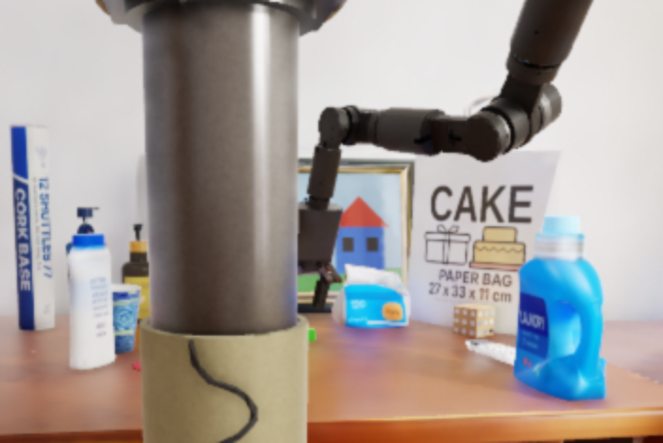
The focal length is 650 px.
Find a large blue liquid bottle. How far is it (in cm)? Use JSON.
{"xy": [550, 342], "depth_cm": 87.2}
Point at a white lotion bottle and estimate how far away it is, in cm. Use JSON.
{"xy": [85, 340], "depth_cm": 98.3}
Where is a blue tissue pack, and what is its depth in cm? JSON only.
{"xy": [356, 304], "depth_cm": 131.1}
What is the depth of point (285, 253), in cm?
55.9
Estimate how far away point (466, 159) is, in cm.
128.6
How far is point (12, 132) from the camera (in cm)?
122.6
